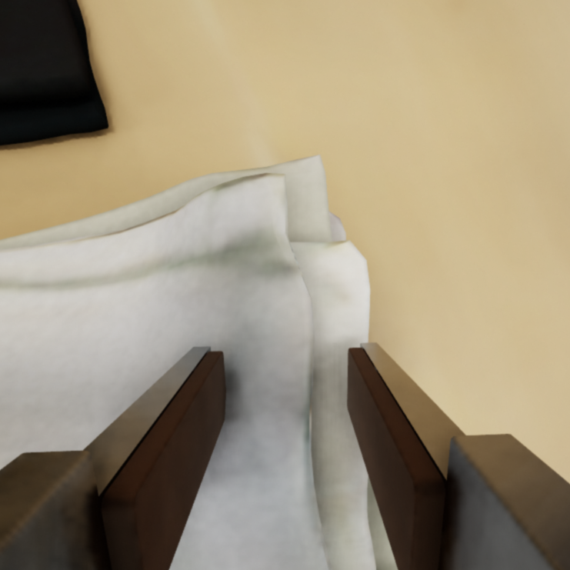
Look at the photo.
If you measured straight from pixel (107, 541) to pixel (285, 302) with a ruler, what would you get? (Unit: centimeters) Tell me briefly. About 5.5 cm, straight-line.
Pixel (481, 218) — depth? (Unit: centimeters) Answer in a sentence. Its depth is about 24.7 cm.
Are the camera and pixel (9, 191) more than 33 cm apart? No.
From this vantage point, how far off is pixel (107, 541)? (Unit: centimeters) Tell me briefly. 3.4 cm.
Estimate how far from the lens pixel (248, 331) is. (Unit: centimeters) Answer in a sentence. Pixel (248, 331) sits about 8.4 cm away.
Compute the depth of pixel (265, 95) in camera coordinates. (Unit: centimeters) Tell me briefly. 23.5 cm, roughly.
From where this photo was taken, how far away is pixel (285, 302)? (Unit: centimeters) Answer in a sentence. The camera is 8.2 cm from pixel (285, 302).
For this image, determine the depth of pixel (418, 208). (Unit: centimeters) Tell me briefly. Estimated at 23.9 cm.
